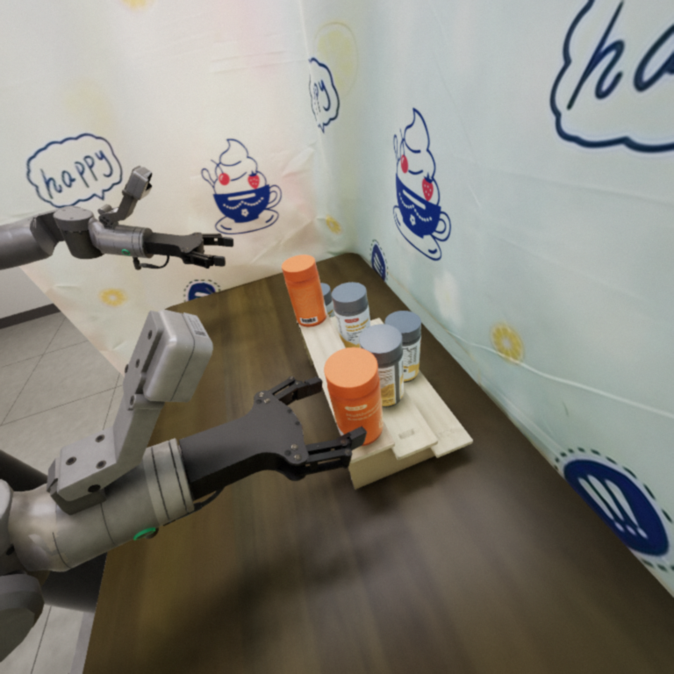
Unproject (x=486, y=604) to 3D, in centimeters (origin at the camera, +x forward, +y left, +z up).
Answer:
(32.3, -15.8, -28.2)

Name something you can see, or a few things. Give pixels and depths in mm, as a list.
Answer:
- wooden tiered shelf (415, 420): 400 mm
- orange bottle (316, 312): 496 mm

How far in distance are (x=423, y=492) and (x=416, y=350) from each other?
0.194m

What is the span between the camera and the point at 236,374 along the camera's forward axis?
63.0 cm

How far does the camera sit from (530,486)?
0.398 m

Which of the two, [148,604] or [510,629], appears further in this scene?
[148,604]

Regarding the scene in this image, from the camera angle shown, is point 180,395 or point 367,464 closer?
point 180,395

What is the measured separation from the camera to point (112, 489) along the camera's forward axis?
20.1 cm

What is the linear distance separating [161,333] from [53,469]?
0.113 m

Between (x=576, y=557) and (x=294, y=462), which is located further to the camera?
(x=576, y=557)

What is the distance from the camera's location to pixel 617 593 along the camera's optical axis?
31.4 centimetres

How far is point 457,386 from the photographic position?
20.75 inches

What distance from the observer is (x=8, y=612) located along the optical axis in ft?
0.511

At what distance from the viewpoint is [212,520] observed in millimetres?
426

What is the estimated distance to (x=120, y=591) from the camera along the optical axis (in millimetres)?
381

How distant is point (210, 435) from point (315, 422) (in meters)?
0.277

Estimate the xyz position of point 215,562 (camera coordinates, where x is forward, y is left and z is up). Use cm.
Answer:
(38.9, 15.4, -28.6)
